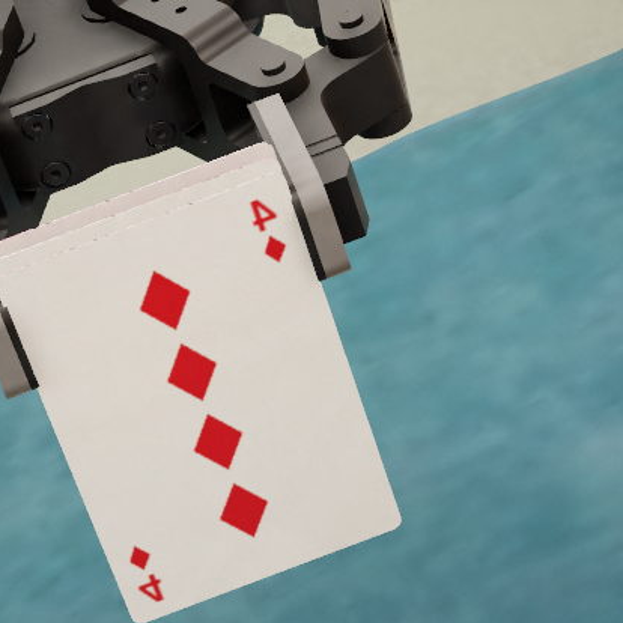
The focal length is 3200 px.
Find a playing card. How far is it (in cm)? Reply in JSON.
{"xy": [170, 447], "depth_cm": 61.5}
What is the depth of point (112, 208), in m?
0.590
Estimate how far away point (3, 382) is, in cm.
59.8
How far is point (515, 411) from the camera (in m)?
0.927
